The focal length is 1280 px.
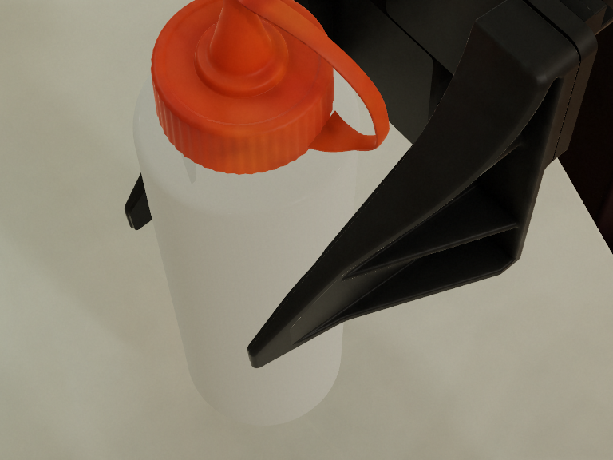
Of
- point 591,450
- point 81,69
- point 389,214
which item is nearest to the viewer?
point 389,214

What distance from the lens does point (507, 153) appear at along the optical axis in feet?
1.003

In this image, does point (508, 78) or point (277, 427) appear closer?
point (508, 78)

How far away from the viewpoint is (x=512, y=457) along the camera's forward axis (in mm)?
450

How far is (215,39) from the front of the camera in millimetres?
276

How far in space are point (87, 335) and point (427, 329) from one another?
0.125m

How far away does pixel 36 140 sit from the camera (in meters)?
0.513

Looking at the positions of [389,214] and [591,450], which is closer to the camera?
[389,214]

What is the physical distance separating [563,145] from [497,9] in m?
0.047

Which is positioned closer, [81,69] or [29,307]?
[29,307]

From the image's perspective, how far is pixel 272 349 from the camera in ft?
1.122

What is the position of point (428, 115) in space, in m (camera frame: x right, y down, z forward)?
(0.034, -0.032, 0.357)

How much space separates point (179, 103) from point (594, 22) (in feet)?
0.308

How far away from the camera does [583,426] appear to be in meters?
0.455

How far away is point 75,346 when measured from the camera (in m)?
0.471

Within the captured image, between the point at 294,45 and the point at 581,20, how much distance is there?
0.062 meters

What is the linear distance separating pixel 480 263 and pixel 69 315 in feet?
0.600

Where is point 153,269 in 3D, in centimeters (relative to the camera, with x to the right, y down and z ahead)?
(-5.8, 1.5, 48.6)

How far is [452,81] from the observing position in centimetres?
29.2

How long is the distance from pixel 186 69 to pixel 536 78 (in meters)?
0.076

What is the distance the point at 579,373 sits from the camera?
0.464 metres

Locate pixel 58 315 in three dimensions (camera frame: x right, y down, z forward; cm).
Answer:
(-9.2, 3.2, 47.7)

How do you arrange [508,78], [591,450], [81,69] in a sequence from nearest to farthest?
[508,78] → [591,450] → [81,69]
